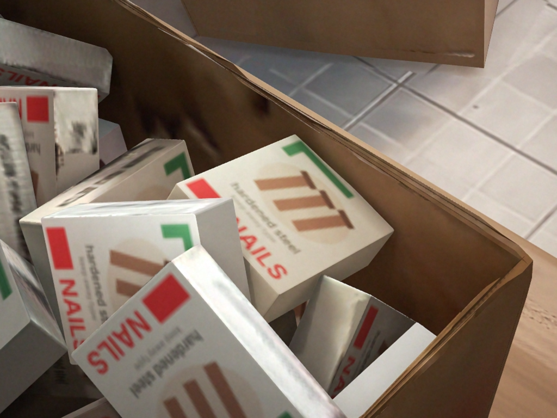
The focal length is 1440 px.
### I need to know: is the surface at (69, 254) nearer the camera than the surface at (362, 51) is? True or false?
True.

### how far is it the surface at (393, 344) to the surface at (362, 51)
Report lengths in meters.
About 1.545 m.

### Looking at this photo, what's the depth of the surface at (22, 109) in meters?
About 0.690 m.

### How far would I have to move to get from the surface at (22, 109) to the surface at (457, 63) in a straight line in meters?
About 1.510 m.

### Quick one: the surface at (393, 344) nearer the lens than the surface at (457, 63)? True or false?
True.

